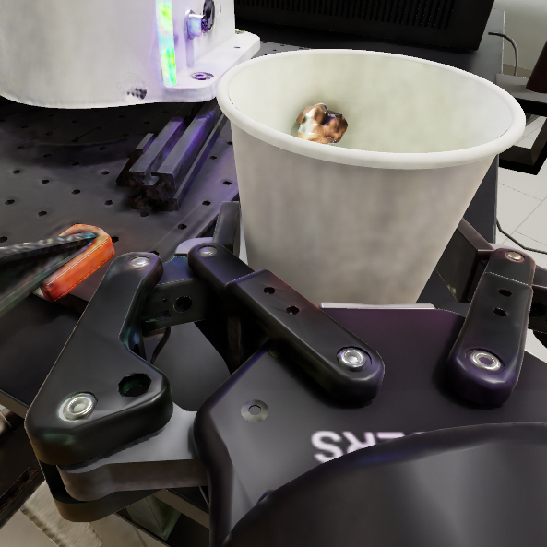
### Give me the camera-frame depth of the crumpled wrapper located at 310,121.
approx. 14.4 centimeters

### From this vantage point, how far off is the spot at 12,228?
approx. 21.1 centimeters

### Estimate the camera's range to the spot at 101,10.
approx. 20.9 centimeters

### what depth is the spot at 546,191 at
approx. 170.1 centimeters

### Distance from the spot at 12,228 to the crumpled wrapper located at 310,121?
approx. 17.1 centimeters

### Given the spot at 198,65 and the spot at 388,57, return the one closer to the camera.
the spot at 388,57

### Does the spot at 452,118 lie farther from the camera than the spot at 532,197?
no

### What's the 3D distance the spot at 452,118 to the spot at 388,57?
approx. 3.4 centimeters

